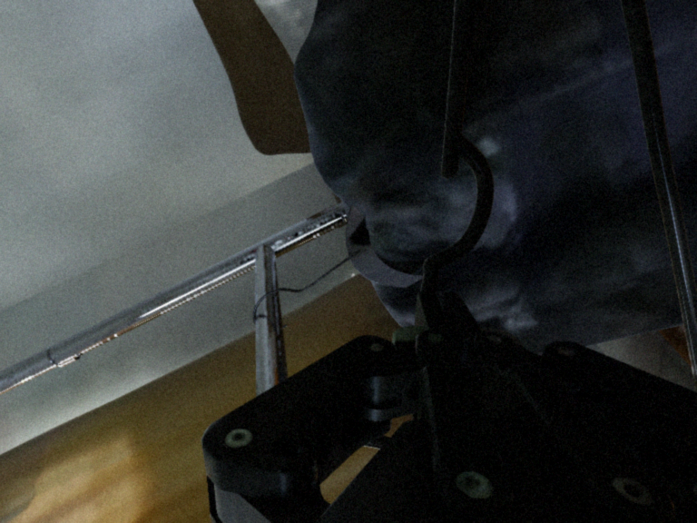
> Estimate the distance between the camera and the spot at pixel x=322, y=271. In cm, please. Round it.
166
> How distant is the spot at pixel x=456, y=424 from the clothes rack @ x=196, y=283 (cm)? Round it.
42
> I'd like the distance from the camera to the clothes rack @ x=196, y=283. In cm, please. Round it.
46
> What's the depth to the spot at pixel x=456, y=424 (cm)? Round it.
8
